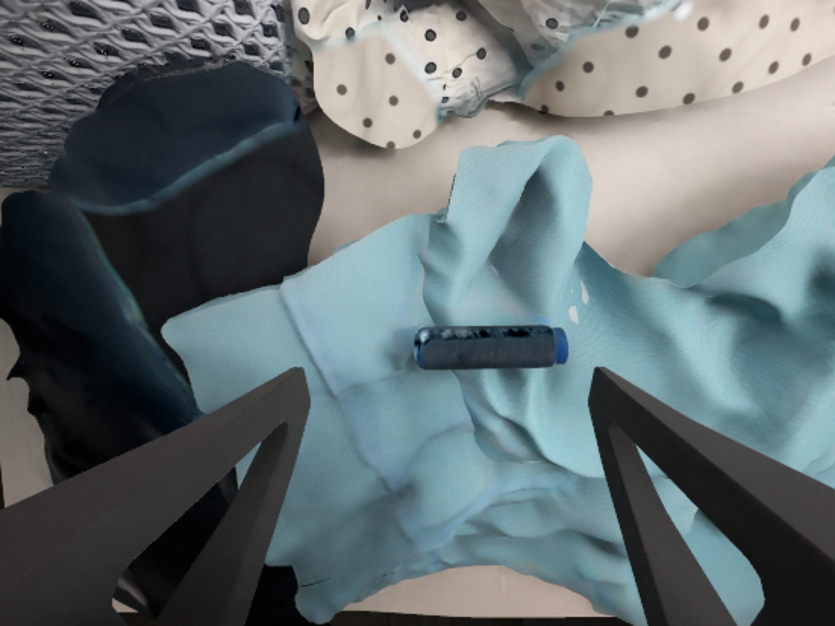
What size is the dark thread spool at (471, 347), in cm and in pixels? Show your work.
Physical size ≈ 6.1 cm
Opposite edges: (414, 348), (568, 346)
Size in pixels = √((568 - 414)² + (348 - 346)²) = 154 px
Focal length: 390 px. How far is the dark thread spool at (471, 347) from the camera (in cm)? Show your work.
Depth = focal length · physical size / size in pixels = 390 · 6.1 / 154 = 15.4 cm
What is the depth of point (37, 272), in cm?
26.1
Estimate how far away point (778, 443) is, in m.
0.140
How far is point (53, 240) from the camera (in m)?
0.253
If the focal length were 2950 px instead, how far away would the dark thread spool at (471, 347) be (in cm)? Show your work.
Depth = focal length · physical size / size in pixels = 2950 · 6.1 / 154 = 116.9 cm
